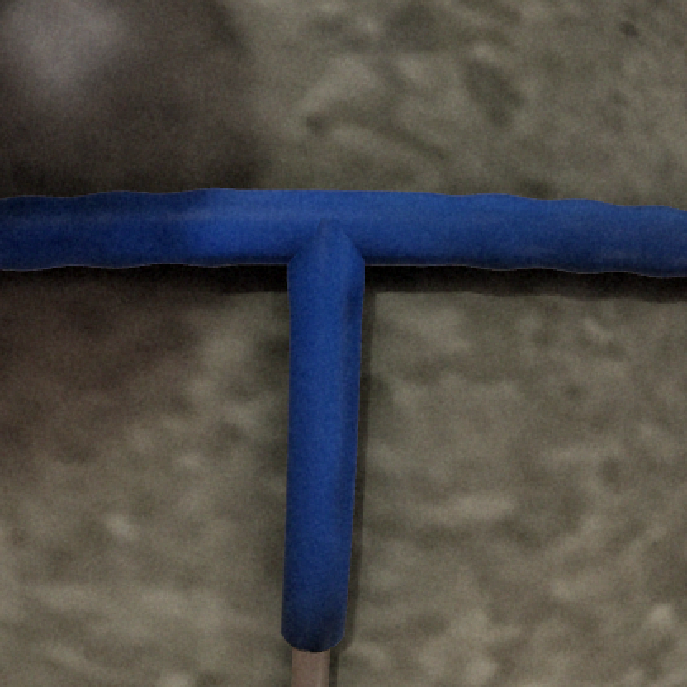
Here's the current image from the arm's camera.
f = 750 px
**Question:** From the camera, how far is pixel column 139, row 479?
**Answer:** about 0.134 meters

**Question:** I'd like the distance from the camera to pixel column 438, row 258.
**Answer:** about 0.129 meters

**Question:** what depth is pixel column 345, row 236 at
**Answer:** about 0.125 meters

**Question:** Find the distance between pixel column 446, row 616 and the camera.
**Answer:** about 0.141 meters

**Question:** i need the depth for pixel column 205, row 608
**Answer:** about 0.135 meters

